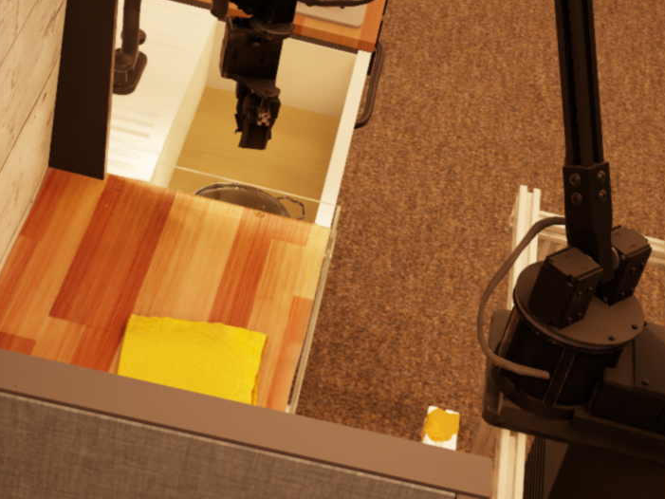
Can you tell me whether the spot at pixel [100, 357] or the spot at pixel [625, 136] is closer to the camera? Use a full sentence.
Depth-wise, of the spot at pixel [100, 357] and the spot at pixel [625, 136], the nearer is the spot at pixel [100, 357].

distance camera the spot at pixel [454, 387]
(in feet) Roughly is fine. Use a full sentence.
Looking through the camera, the spot at pixel [454, 387] is about 7 feet away.

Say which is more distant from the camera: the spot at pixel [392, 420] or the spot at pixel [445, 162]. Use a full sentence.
Between the spot at pixel [445, 162] and the spot at pixel [392, 420], the one that lies farther from the camera is the spot at pixel [445, 162].

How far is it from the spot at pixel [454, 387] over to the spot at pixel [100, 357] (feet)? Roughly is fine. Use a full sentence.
The distance from the spot at pixel [454, 387] to the spot at pixel [100, 357] is 3 feet.

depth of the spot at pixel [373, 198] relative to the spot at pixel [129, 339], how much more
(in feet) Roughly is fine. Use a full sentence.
The spot at pixel [373, 198] sits deeper in the scene than the spot at pixel [129, 339], by 4 feet.

